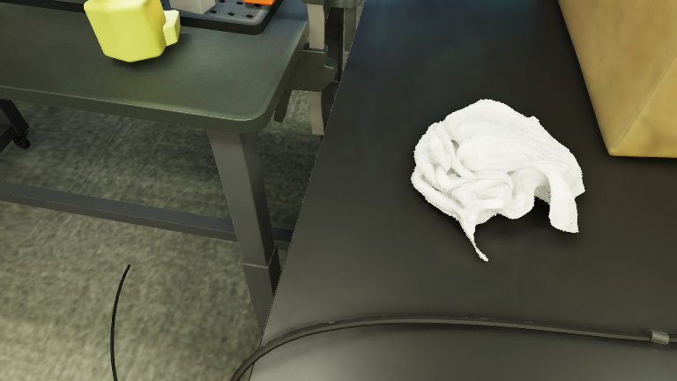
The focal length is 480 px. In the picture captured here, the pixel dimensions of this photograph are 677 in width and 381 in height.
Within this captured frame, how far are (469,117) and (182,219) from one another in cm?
91.2

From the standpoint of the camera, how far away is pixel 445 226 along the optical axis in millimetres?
483

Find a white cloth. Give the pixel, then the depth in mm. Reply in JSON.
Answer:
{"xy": [468, 147], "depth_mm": 505}

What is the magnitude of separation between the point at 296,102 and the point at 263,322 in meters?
0.932

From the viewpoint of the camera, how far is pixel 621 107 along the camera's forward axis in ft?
1.691

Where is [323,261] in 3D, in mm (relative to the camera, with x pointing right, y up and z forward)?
(-15, -68, 462)

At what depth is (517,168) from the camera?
18.21 inches

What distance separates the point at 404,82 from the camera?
2.038ft

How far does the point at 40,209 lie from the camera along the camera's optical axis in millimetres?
1436

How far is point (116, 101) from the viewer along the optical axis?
19.62 inches

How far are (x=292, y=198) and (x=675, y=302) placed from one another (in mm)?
1097

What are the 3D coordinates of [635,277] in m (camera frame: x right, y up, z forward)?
(0.271, -0.079, 0.442)

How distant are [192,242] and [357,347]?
3.370ft

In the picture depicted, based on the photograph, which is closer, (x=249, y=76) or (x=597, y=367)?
(x=597, y=367)

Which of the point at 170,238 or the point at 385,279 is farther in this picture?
the point at 170,238

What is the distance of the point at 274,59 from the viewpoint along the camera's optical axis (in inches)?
21.38

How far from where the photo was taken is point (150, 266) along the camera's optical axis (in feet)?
4.275
